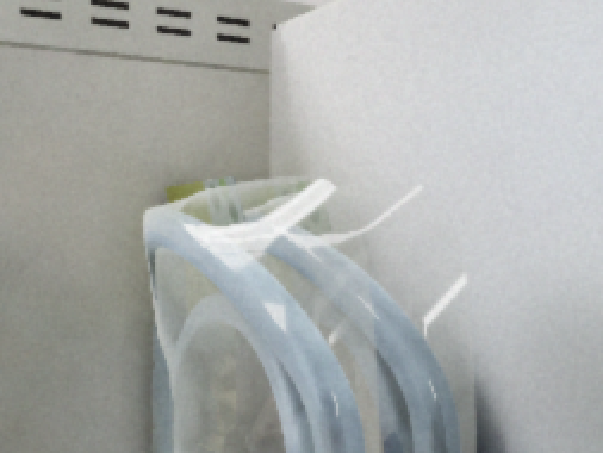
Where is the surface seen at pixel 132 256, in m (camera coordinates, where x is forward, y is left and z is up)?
(0.348, 0.067, -0.012)

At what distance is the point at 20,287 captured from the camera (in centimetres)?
32.9

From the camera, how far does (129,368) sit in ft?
1.14

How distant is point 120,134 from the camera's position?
347 mm

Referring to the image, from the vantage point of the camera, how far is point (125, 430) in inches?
13.63

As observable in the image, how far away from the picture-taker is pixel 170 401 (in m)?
0.33

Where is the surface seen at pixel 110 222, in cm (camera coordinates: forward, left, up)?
(34.5, 7.5, 0.1)

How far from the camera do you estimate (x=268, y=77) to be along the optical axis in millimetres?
376

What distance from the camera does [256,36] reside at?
0.37 meters

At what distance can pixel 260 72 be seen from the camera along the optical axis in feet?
1.24

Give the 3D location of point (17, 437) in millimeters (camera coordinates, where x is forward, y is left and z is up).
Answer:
(328, 107, -80)

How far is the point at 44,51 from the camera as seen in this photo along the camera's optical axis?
0.33 meters
